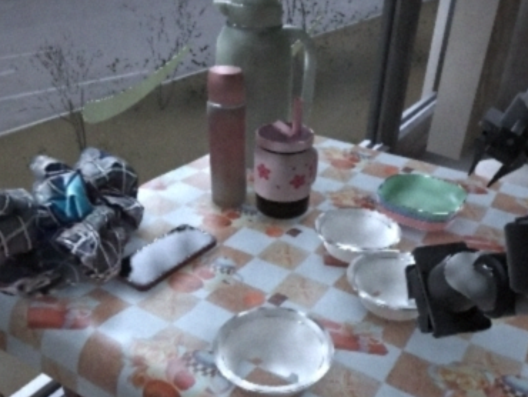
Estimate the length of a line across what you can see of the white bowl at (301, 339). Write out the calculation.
True size ~ 13.3 cm
Opposite edges: (212, 352), (333, 352)
Apparent size = 333 - 212 = 121 px
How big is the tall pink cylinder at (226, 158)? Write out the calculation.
True size ~ 18.4 cm
Opposite edges: (226, 106), (226, 208)
Apparent size = 208 - 106 = 102 px
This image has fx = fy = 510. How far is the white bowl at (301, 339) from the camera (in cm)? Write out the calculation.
Distance = focal length * true size / apparent size = 510 * 13.3 / 121 = 56.1 cm
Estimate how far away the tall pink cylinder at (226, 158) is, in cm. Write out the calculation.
Distance = focal length * true size / apparent size = 510 * 18.4 / 102 = 92.0 cm
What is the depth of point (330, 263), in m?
0.79
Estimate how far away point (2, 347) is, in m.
0.70
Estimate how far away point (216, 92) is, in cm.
80.4
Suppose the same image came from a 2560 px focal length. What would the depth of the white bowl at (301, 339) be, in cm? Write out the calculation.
Distance = focal length * true size / apparent size = 2560 * 13.3 / 121 = 281.4 cm
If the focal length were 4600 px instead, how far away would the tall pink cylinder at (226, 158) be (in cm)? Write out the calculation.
Distance = focal length * true size / apparent size = 4600 * 18.4 / 102 = 829.8 cm
